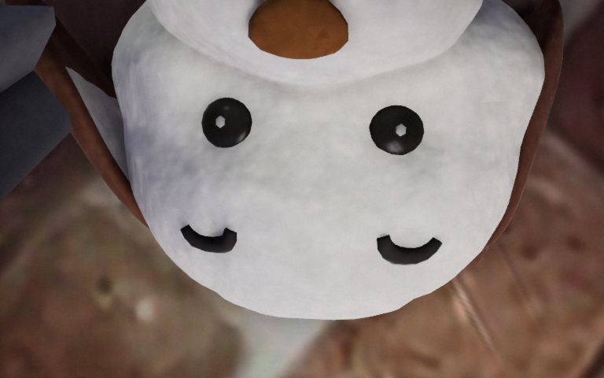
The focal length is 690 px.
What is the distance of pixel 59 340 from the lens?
6.02 inches

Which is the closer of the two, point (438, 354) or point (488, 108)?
point (488, 108)

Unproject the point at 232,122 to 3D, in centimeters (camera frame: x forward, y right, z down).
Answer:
(10.1, -1.0, -1.0)

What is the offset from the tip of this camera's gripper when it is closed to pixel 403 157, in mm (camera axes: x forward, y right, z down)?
(-15, 9, 19)

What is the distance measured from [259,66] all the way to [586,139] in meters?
0.094

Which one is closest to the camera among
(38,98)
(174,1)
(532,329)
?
(174,1)

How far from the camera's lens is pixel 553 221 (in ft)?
0.490

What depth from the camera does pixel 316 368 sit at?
14.9 centimetres

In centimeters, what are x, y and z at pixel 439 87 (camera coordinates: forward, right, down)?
(10.0, 2.0, -1.5)

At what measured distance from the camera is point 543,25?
0.126 metres

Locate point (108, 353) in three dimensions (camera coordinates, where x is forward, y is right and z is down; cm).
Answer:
(15.2, -4.3, 3.6)

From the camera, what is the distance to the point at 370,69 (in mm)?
87

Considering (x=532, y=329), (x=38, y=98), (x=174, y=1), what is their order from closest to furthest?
(x=174, y=1) → (x=38, y=98) → (x=532, y=329)

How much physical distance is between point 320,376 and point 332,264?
5.4 centimetres

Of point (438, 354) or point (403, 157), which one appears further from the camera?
point (438, 354)

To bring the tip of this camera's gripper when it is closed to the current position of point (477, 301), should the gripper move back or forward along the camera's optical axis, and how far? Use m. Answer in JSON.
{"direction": "forward", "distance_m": 0.032}

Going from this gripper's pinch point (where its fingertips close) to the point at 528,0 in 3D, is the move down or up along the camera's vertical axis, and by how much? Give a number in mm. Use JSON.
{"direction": "up", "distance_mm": 19}

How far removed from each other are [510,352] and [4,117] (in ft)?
0.363

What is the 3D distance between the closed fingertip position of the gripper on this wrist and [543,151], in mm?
60

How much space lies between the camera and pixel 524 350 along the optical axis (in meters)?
0.148

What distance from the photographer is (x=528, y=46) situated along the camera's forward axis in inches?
4.22

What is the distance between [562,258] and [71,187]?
110 millimetres

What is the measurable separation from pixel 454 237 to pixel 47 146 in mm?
62

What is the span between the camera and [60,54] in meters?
0.119

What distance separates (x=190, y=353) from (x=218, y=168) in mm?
64

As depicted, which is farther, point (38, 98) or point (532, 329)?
point (532, 329)

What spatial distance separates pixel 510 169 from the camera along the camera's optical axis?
0.364ft
